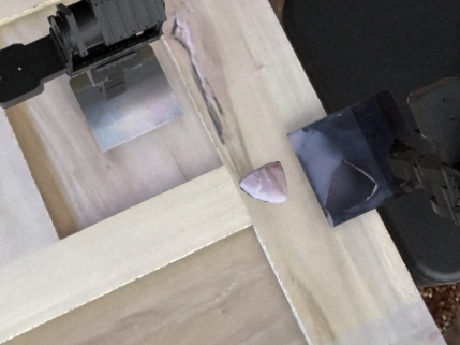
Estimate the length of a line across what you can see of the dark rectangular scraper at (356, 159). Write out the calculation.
True size ~ 13.3 cm
Edge pixels: (309, 181), (412, 134)
Apparent size = sqrt((412 - 309)**2 + (181 - 134)**2) = 113 px
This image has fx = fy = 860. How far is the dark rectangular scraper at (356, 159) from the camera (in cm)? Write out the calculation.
Distance from the camera = focal length * true size / apparent size = 860 * 13.3 / 113 = 101.2 cm
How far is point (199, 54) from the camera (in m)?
1.05
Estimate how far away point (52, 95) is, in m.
1.05
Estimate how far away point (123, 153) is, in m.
1.04
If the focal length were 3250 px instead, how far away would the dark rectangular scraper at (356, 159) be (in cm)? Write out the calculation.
Distance from the camera = focal length * true size / apparent size = 3250 * 13.3 / 113 = 382.5 cm
